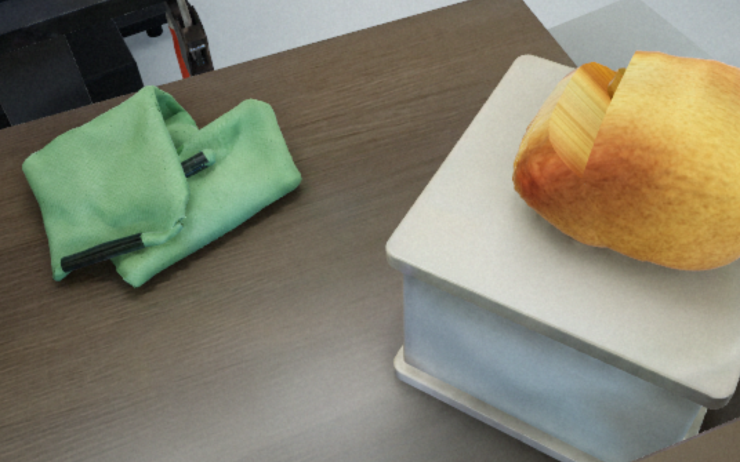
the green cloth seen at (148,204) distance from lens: 50 cm.
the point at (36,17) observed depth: 65 cm.
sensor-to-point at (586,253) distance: 36 cm.
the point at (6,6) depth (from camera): 66 cm.
